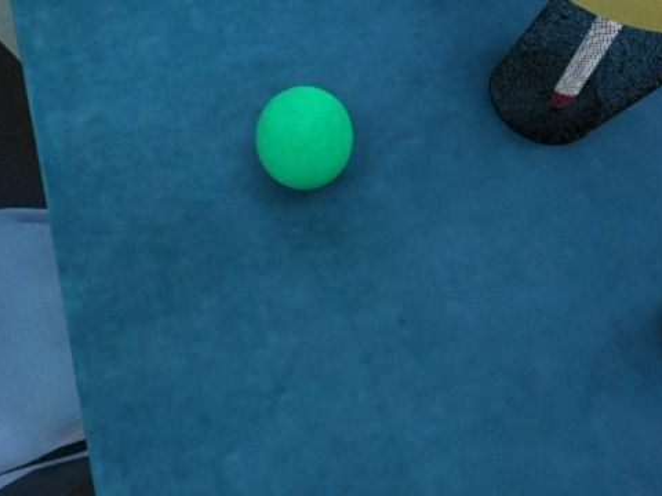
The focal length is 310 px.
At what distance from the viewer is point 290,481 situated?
157 mm

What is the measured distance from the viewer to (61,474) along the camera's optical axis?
36.7 cm

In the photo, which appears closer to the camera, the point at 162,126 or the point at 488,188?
the point at 162,126

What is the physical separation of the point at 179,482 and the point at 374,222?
175 millimetres

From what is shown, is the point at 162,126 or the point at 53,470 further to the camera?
the point at 53,470

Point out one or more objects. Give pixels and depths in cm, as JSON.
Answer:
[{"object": "black pen cup", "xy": [575, 121], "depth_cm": 21.0}, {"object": "green ball", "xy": [306, 127], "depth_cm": 15.0}]

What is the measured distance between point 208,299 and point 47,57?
0.204 meters

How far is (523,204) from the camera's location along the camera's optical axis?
218 mm

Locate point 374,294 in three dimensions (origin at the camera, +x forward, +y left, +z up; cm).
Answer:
(18.8, -2.5, -2.7)

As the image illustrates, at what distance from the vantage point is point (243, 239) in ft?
0.605

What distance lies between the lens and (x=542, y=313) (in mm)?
200

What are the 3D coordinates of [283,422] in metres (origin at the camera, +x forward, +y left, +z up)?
(0.163, 0.026, -0.092)

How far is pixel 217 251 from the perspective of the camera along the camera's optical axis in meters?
0.180

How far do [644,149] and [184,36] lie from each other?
13.34 inches

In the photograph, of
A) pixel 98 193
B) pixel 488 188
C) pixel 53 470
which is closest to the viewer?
pixel 98 193

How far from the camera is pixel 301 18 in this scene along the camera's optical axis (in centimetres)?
23.4

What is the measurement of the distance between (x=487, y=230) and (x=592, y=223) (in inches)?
2.85

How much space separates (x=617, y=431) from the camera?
18.9 centimetres
